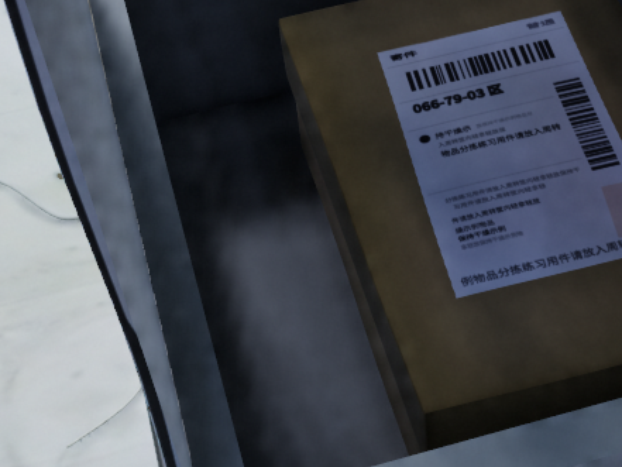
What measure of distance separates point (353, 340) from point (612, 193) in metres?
0.113

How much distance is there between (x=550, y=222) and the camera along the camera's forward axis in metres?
0.426

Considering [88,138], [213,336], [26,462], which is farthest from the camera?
[26,462]

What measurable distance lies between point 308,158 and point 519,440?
0.222 metres

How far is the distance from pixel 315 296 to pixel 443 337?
0.106 metres

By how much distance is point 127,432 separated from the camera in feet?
6.520

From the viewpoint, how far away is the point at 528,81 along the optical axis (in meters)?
0.474

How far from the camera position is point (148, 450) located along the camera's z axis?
196.1 centimetres

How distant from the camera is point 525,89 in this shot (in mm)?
471

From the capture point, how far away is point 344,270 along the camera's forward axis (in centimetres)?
50.4

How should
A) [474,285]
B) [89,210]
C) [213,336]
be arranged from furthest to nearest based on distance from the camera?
[213,336] > [474,285] > [89,210]

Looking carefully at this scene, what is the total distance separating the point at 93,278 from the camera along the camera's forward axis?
7.238 feet

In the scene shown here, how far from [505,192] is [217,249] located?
0.439 ft

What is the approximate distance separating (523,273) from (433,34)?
12.6 cm

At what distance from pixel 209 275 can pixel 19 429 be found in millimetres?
1588

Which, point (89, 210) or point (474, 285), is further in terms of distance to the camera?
point (474, 285)

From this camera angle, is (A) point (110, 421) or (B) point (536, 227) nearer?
(B) point (536, 227)

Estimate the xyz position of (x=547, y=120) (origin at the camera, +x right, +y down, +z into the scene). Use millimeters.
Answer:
(85, -41, 459)

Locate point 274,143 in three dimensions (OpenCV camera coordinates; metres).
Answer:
(-0.016, -0.039, 0.556)

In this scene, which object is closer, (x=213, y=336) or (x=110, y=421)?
(x=213, y=336)

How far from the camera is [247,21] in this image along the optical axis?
544 mm

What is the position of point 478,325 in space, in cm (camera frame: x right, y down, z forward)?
(5.3, 2.9, 40.0)

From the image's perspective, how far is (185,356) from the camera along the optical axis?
0.374 meters
